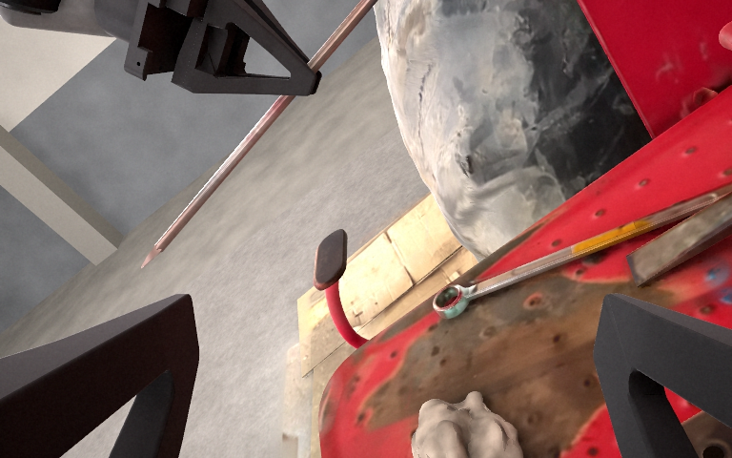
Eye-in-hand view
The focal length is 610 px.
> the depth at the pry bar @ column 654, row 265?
approx. 40.7 cm
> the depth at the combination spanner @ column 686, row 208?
approx. 42.5 cm
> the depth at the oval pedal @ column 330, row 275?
approx. 50.4 cm
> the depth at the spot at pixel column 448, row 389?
approx. 45.4 cm
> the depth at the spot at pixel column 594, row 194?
approx. 50.8 cm
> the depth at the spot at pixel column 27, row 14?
approx. 39.6 cm
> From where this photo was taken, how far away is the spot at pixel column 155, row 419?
approx. 9.6 cm
